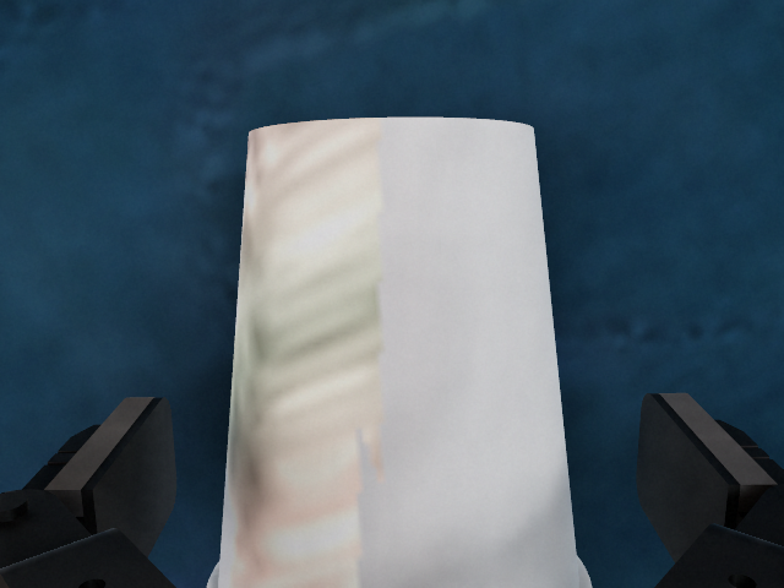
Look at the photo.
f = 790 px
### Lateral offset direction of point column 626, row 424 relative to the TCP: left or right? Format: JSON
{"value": "right"}

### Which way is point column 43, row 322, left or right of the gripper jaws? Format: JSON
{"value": "left"}

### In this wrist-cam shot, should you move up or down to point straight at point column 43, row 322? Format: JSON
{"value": "up"}

